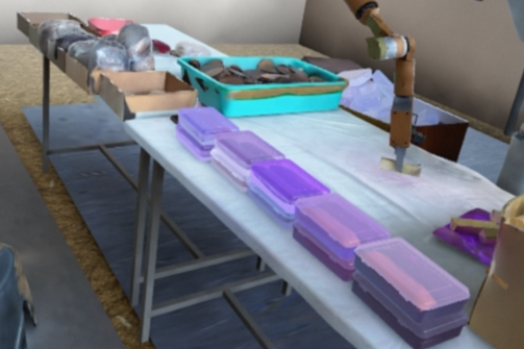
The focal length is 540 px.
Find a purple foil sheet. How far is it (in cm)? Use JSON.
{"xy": [464, 241], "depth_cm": 106.8}
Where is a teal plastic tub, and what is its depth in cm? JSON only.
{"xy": [277, 103], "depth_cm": 162.9}
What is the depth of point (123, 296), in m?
1.89
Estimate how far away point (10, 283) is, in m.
1.41
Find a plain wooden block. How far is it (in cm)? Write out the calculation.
Position in the image: (414, 168)
Edge pixels: (380, 162), (420, 171)
Apparent size = √((420 - 380)² + (171 - 162)²) = 41 px
Real size ≈ 9.5 cm
Depth = focal length · real size / apparent size = 540 · 9.5 / 41 = 125.1 cm
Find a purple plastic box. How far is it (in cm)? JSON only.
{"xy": [406, 326], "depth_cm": 76.6}
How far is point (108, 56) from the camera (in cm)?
160.3
